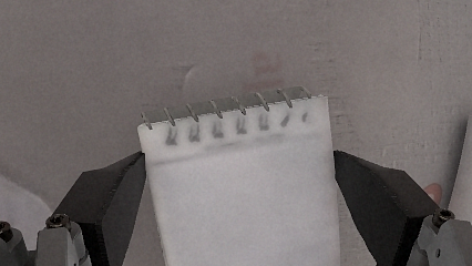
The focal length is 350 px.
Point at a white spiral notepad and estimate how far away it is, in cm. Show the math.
Pixel: (218, 155)
Edges: (155, 217), (336, 197)
Span in pixels = √((336 − 155)² + (217 − 197)²) = 182 px
Actual span ≈ 7.0 cm
Depth = focal length × actual span / span in pixels = 350 × 7.0 / 182 = 13.5 cm
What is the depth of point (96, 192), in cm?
8.6
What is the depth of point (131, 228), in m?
0.102
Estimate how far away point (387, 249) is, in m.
0.082
